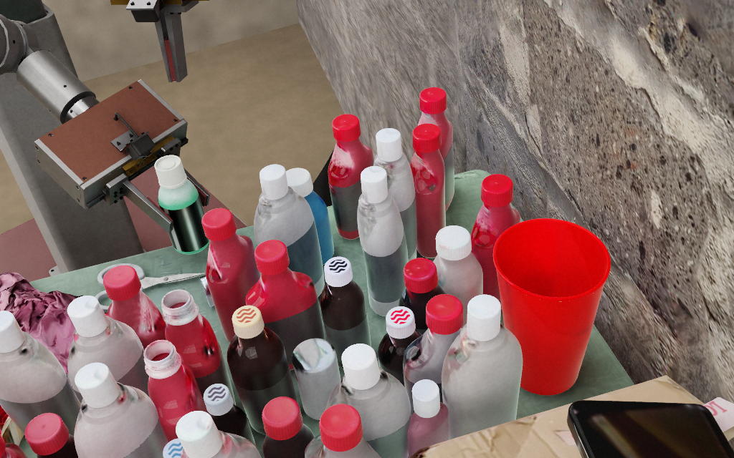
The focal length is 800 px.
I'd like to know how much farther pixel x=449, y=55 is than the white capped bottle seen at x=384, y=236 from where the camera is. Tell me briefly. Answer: Measured from the camera, pixel x=449, y=55 sits behind the white capped bottle seen at x=384, y=236 by 48.3cm.
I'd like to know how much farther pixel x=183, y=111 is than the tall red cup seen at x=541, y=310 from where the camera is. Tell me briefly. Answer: Measured from the camera, pixel x=183, y=111 sits behind the tall red cup seen at x=541, y=310 by 191.8cm.
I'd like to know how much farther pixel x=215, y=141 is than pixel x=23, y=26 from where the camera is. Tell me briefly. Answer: Measured from the camera, pixel x=215, y=141 sits behind pixel x=23, y=26 by 150.8cm.
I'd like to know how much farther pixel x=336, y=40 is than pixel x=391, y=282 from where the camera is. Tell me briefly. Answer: Measured from the camera, pixel x=336, y=40 sits behind pixel x=391, y=282 by 146.2cm.
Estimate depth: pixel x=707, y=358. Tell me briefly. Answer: Relative to the camera, pixel x=707, y=358 sits at a depth of 70.5cm.
